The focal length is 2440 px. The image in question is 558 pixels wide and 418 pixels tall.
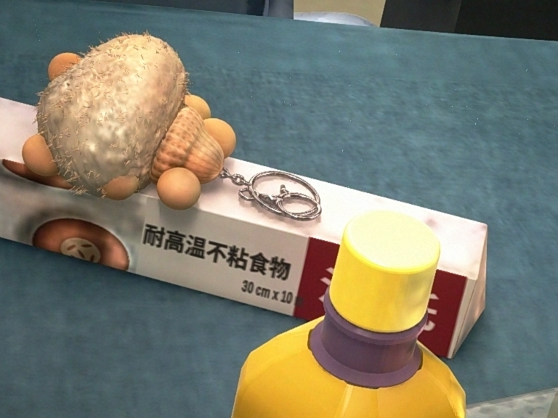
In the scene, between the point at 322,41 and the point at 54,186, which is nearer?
the point at 54,186

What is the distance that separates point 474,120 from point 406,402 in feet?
1.425

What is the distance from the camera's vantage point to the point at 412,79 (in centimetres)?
117.1

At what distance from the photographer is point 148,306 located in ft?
3.290

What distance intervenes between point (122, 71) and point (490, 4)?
378mm

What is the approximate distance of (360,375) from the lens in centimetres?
72.9

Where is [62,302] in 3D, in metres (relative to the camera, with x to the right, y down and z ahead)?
(-0.089, 0.038, 0.995)

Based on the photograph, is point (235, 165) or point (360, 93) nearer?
point (235, 165)

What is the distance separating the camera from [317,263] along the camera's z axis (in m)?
0.996

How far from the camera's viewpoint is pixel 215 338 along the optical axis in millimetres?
994

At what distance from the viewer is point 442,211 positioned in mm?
1090

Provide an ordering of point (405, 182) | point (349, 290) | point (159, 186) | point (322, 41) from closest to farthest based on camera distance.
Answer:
1. point (349, 290)
2. point (159, 186)
3. point (405, 182)
4. point (322, 41)

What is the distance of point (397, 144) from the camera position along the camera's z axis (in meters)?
1.126

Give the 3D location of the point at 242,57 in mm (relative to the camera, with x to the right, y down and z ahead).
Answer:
(-17, -72, 1161)

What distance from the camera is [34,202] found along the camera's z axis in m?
1.007

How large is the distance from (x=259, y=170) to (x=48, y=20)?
18.7 centimetres

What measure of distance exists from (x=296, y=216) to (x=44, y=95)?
113mm
